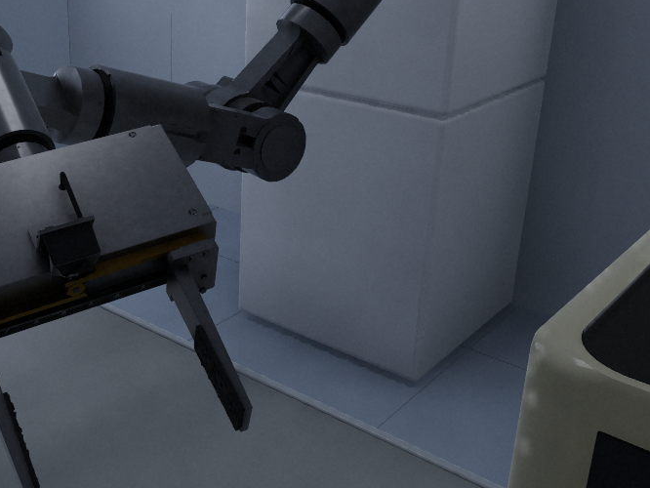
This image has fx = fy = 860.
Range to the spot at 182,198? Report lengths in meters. 0.47 m
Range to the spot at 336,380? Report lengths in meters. 2.28 m
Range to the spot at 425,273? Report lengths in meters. 2.14 m
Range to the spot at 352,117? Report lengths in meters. 2.12 m
